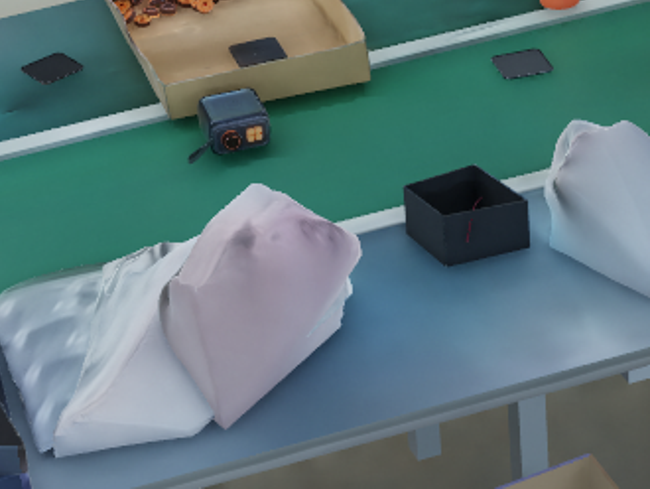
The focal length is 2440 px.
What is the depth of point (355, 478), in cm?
389.2
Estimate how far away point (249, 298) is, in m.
2.758
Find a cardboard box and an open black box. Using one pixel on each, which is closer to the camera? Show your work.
Cardboard box: pixel (306, 16), depth ≈ 371.4 cm
Open black box: pixel (477, 221), depth ≈ 304.6 cm
Compare the depths: 304.6 < 371.4
Closer: open black box
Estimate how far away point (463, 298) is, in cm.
300.1
